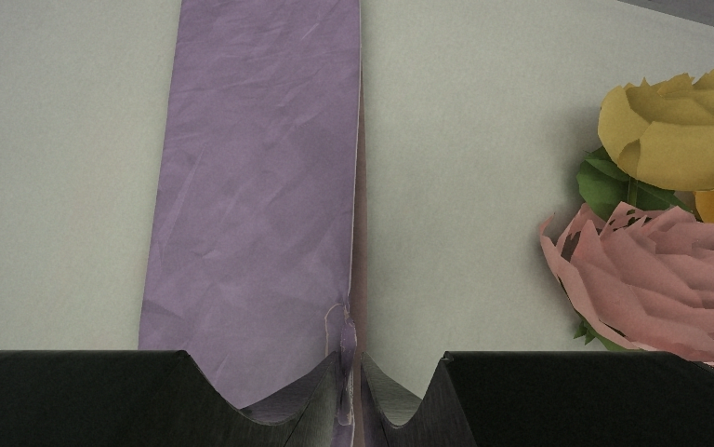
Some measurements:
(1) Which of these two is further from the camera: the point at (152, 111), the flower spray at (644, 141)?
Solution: The point at (152, 111)
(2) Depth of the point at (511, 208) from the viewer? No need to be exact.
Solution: ~16 cm
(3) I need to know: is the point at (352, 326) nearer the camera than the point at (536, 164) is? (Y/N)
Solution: Y
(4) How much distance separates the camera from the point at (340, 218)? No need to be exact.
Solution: ~14 cm
